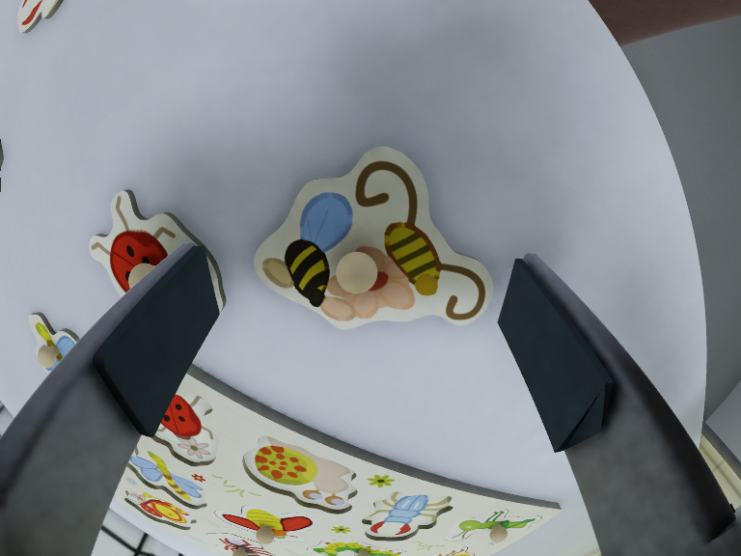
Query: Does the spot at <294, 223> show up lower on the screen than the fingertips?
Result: No.
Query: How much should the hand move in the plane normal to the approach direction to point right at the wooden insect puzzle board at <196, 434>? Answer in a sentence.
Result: The gripper should go 8.5 centimeters left and 9.4 centimeters down.
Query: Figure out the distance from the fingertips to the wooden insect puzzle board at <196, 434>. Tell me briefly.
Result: Around 12.6 centimeters to the wooden insect puzzle board.
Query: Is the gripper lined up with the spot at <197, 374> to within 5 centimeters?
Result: No.
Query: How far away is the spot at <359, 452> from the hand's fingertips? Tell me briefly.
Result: About 9.7 centimeters from the spot at <359, 452>.
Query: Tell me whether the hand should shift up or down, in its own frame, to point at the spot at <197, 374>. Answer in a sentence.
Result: To aim directly at the spot at <197, 374>, the end effector must shift, in its own frame, down.
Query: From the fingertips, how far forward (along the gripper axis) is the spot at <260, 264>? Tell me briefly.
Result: Around 2.3 centimeters to go.
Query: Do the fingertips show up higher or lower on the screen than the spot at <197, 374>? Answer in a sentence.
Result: The fingertips are higher in the image.
